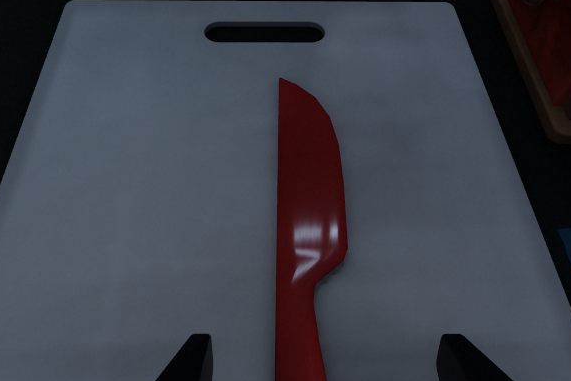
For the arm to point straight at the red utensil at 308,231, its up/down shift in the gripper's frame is 43 mm down.
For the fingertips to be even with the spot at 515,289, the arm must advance 95 mm.
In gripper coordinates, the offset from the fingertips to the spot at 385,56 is 59 mm to the right, 18 mm up and 229 mm forward.
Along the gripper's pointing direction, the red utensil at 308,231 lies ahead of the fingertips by 113 mm.
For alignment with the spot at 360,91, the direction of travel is right.
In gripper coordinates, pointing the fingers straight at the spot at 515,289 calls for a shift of 101 mm to the right and 64 mm down.
